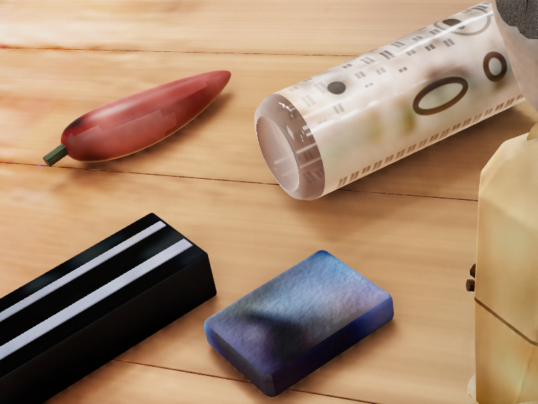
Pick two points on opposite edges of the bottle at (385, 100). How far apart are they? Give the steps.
True span ≈ 6.3 cm
Edge pixels: (365, 53), (409, 154)
Apparent span = √((409 − 365)² + (154 − 53)²) = 110 px
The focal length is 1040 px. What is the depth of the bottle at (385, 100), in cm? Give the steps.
Distance = focal length × true span / apparent span = 1040 × 6.3 / 110 = 59.6 cm
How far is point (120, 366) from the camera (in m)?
0.526
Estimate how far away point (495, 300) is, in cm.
27.6
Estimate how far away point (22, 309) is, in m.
0.530
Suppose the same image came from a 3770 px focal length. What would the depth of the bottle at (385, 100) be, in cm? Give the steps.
Distance = focal length × true span / apparent span = 3770 × 6.3 / 110 = 215.9 cm
